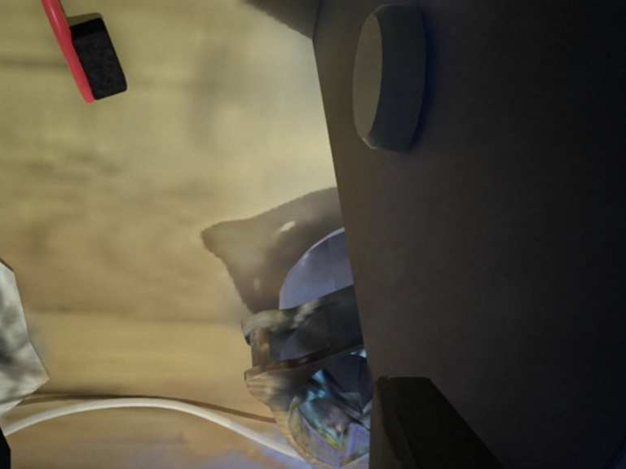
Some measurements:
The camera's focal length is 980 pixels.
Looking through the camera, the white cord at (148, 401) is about 45 cm away.
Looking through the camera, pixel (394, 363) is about 21 cm away.
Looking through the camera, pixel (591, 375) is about 12 cm away.
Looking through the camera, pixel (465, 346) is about 16 cm away.
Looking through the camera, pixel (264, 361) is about 35 cm away.
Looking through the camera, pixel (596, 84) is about 12 cm away.
